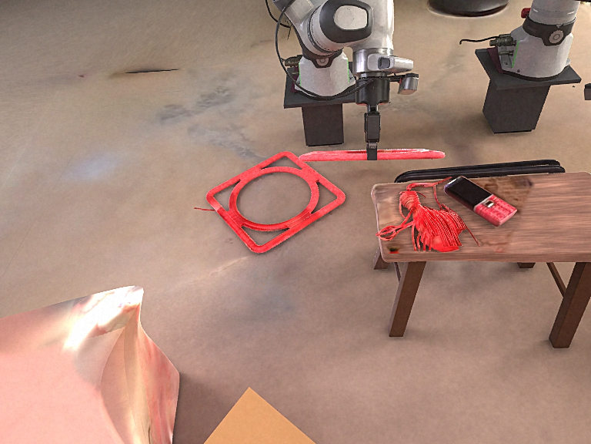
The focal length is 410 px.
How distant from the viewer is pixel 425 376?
0.854 metres

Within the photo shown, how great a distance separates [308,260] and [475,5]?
1.664 meters

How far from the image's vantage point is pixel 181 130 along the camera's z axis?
1.599m

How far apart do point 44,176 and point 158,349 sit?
1.018m

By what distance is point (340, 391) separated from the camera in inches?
33.54

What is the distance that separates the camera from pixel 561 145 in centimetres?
129.7

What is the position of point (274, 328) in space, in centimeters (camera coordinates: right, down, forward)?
(-5.0, 25.1, 96.9)

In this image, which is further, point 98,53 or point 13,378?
point 98,53

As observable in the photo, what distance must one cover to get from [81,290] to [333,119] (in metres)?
0.902

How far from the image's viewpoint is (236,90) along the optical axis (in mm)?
1763

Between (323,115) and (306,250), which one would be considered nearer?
(306,250)

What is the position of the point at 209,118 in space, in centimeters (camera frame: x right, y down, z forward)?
(-34.1, -41.1, 163.7)

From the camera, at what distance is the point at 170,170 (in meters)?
1.433

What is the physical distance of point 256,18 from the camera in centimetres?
229.3

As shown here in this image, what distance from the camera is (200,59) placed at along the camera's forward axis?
201.3 centimetres

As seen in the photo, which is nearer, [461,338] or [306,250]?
[461,338]

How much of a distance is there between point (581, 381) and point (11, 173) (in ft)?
6.070

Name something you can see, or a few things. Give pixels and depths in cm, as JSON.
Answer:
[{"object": "wooden stool", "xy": [552, 197], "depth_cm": 74.3}, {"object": "red string tassels", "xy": [448, 230], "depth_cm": 70.4}, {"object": "mobile phone", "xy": [467, 188], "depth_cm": 75.3}]
